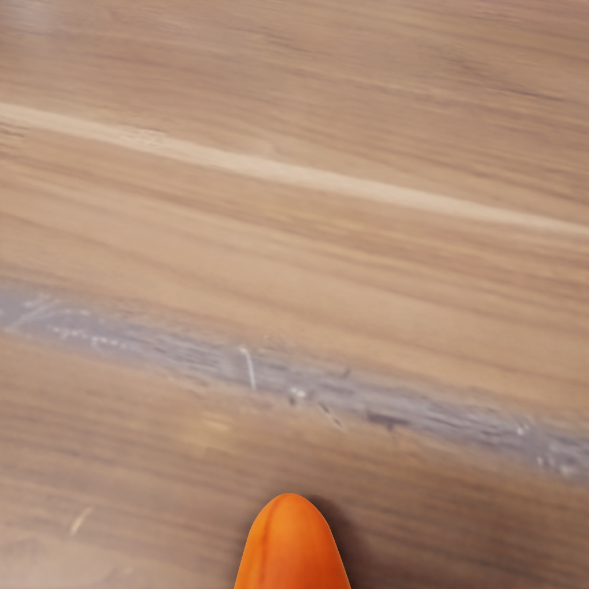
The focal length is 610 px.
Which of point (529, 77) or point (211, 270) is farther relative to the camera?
point (529, 77)

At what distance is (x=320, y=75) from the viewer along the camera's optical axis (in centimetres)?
30.8

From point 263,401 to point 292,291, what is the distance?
0.154ft

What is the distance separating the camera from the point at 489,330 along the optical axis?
22.8 centimetres

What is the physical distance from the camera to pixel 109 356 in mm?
224

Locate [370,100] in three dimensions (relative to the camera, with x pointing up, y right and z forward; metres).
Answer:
(0.095, 0.037, 0.297)

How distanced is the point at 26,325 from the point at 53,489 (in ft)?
0.22

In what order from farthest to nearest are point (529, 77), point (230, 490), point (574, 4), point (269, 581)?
point (574, 4) → point (529, 77) → point (230, 490) → point (269, 581)

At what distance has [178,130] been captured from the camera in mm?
288

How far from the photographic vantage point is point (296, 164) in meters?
0.28

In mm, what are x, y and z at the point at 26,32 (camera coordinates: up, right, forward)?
(143, -146, 329)

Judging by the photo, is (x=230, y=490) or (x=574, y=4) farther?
(x=574, y=4)

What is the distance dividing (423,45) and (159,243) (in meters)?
0.18

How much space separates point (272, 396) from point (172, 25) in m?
0.23

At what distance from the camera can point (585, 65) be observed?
1.016 feet

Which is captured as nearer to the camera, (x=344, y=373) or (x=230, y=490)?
(x=230, y=490)

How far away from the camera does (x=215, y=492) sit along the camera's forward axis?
0.20 meters

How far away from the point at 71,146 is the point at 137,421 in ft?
0.47

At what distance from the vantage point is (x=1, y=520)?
194 mm

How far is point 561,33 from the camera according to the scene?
324 millimetres

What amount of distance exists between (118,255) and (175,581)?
12.7 cm

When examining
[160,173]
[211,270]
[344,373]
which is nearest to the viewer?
[344,373]

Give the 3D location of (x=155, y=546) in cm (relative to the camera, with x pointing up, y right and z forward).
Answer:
(-7.9, -4.4, 18.9)
